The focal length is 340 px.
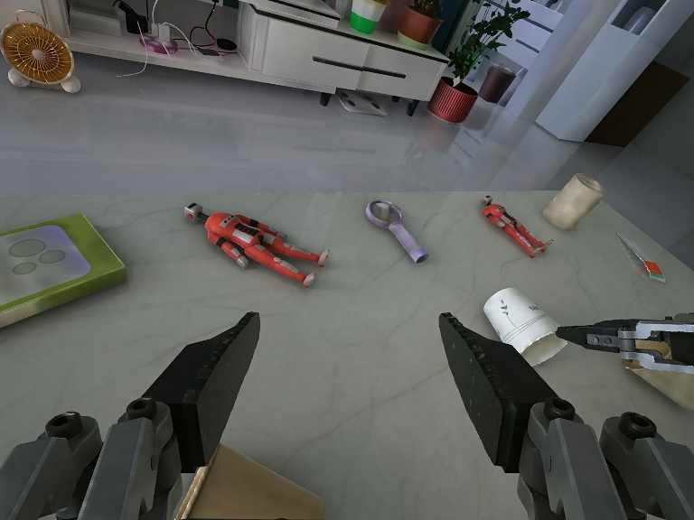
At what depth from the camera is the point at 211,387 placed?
8.4 cm

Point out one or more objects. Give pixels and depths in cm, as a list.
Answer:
- green box (62, 264): 31.1 cm
- orange mini fan (39, 50): 116.5 cm
- beige paper roll (571, 212): 73.0 cm

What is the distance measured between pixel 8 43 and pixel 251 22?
3.013 feet

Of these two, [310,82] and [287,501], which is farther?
[310,82]

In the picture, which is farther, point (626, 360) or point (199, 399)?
point (626, 360)

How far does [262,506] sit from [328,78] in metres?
1.99

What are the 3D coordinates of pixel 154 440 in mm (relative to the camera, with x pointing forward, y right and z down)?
(65, -37, 35)

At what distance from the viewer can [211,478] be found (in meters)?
0.20

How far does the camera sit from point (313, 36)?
165.0 centimetres

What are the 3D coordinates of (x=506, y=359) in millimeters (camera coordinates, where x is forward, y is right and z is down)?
(94, 44, 28)

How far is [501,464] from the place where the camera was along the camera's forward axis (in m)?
0.08

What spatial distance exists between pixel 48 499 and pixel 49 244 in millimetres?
361

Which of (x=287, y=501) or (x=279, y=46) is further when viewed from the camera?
(x=279, y=46)

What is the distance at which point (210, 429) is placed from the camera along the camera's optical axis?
3.30 inches

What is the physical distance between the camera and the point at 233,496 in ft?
0.65

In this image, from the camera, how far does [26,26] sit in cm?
113.0

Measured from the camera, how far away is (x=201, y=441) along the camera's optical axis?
79 mm

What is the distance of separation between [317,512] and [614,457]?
0.690 feet
